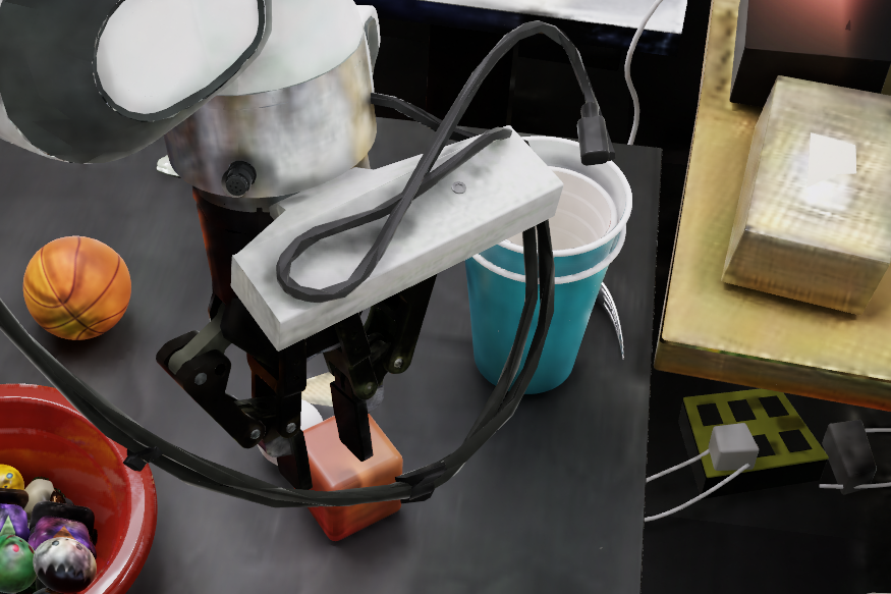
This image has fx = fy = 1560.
Taking depth into account, the small tan box at pixel 840,165 and the orange ball at pixel 91,305 are 0.471 meters apart.
Measured across, the orange ball at pixel 91,305 comes to 0.064 meters.
In camera coordinates, the small tan box at pixel 840,165 has a depth of 0.975 meters.
